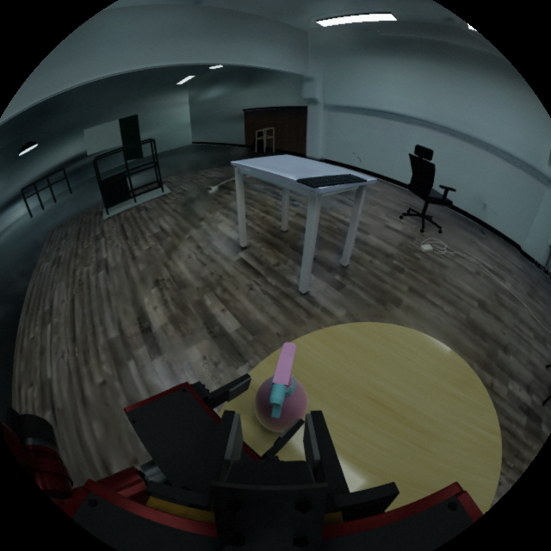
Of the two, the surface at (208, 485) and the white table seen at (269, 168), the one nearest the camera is the surface at (208, 485).
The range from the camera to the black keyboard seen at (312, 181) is one thousand fifteen millimetres.
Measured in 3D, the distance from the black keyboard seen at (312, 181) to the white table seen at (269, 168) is four hundred seven millimetres.
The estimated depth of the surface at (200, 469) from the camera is one hundred twenty-nine millimetres.
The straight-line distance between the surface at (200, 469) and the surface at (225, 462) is one hundred five millimetres.
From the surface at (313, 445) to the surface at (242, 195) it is one thousand seven hundred fifteen millimetres.
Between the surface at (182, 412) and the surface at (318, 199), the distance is one thousand fifty-seven millimetres.
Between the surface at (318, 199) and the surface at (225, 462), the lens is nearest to the surface at (225, 462).
